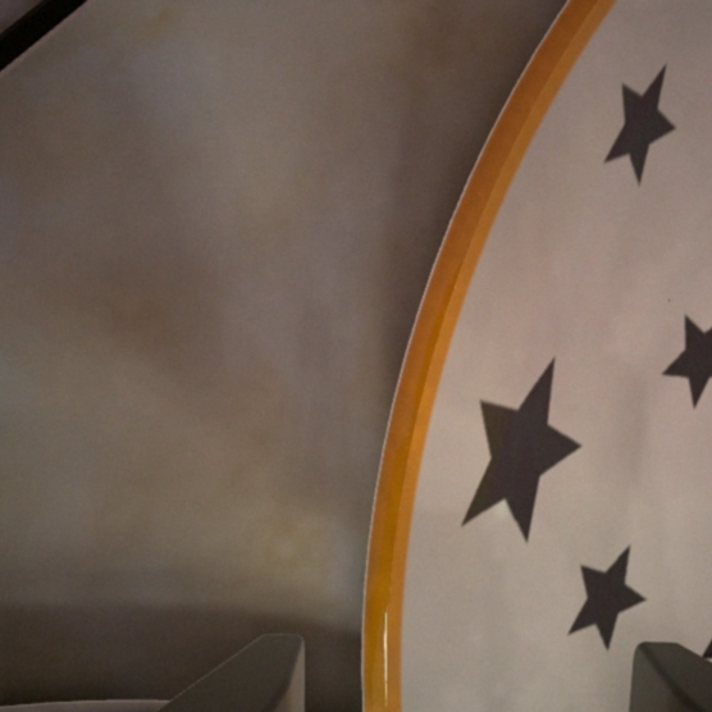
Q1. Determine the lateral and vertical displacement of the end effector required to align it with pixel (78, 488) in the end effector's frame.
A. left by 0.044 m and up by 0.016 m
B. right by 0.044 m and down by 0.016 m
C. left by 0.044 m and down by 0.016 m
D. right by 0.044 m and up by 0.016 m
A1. A

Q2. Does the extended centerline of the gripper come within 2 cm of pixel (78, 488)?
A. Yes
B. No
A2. B

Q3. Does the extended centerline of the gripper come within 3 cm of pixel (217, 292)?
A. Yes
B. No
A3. B

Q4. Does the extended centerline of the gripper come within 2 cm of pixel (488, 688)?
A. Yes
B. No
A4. A

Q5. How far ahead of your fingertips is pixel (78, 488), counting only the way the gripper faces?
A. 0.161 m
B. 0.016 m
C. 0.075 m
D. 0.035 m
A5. B

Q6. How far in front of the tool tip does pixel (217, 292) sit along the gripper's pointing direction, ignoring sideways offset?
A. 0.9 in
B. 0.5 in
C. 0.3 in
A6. A

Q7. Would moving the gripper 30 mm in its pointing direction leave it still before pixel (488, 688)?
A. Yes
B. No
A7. B

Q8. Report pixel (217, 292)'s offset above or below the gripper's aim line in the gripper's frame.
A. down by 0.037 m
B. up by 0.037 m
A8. B

